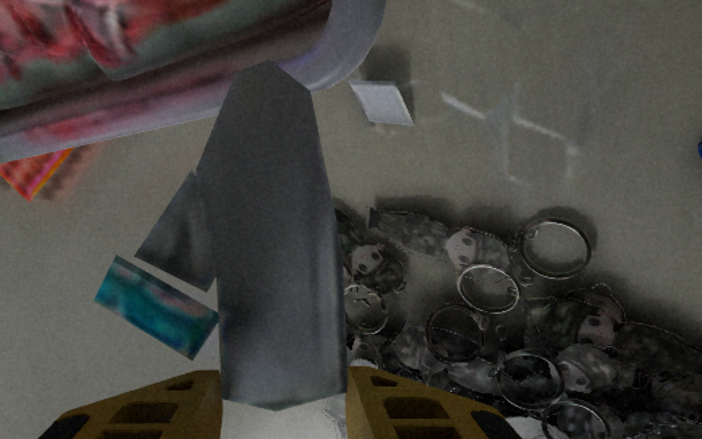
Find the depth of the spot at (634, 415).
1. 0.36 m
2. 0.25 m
2. 0.25 m
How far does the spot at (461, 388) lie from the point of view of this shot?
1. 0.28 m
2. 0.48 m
1. 0.28 m
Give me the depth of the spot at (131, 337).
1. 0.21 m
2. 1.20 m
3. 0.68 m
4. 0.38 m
4. 0.38 m
